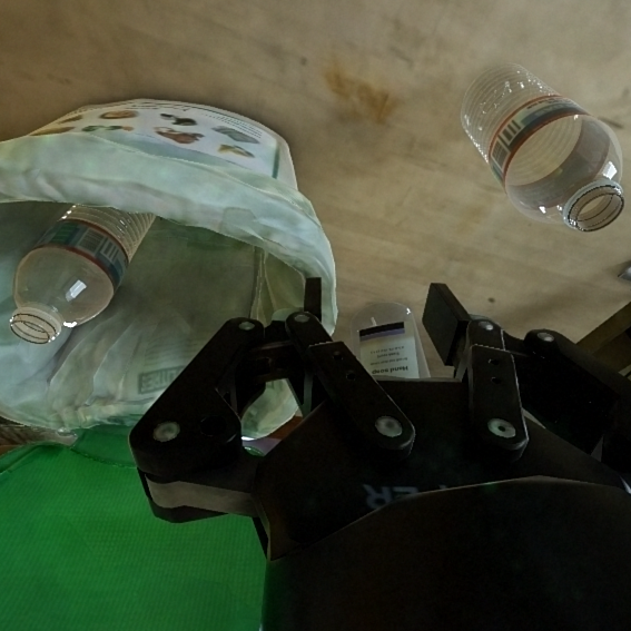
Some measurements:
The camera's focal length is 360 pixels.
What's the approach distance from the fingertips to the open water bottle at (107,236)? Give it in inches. 5.6
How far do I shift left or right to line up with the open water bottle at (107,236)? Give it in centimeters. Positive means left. 19.6
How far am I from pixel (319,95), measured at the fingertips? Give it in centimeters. 24.5
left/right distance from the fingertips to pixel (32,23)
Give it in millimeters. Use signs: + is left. 244
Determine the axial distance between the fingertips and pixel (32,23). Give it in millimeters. 219
